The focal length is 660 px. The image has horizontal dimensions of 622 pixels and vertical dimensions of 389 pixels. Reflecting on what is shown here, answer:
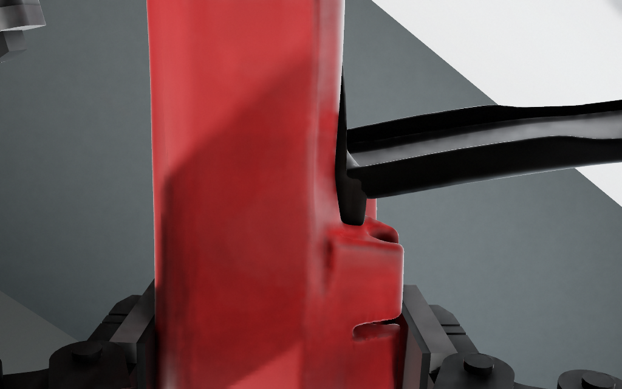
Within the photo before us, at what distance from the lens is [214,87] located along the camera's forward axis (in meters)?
0.11

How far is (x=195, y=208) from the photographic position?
0.384ft

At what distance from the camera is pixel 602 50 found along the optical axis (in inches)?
11.80

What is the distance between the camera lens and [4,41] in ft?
0.53

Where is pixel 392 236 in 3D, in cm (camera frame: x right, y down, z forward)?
(1.7, 0.8, 13.4)

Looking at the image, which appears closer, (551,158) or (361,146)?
(551,158)

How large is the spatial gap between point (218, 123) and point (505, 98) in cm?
54.3

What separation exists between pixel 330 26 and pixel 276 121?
19 millimetres

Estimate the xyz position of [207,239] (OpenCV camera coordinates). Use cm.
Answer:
(-1.9, 0.8, 11.8)

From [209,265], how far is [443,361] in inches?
1.75

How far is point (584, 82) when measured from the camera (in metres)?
0.37

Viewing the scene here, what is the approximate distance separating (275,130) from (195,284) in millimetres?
32

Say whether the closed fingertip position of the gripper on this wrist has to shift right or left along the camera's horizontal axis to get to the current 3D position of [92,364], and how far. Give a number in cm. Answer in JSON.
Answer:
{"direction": "left", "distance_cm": 3.0}

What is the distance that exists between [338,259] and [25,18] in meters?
0.10

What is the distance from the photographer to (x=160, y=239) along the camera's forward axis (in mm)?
120

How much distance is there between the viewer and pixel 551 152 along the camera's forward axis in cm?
12.7

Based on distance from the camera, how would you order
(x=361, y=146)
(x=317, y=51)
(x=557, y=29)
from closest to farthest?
(x=317, y=51) < (x=361, y=146) < (x=557, y=29)

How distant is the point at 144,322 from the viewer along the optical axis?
0.13 meters

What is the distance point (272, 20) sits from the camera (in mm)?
108

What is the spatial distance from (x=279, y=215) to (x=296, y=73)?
2.5 centimetres

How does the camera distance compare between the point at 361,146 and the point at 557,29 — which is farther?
the point at 557,29

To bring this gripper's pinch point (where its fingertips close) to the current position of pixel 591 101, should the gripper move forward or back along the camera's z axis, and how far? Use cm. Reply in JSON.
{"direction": "forward", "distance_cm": 24.4}

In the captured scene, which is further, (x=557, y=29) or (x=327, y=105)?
(x=557, y=29)

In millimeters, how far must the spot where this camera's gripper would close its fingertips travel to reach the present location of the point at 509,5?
251

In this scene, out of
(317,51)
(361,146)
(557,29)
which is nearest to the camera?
(317,51)

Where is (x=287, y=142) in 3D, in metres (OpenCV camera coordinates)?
(-0.004, -0.009, 0.115)

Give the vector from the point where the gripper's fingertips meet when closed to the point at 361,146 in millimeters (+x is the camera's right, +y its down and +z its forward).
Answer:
(19, -43, 20)
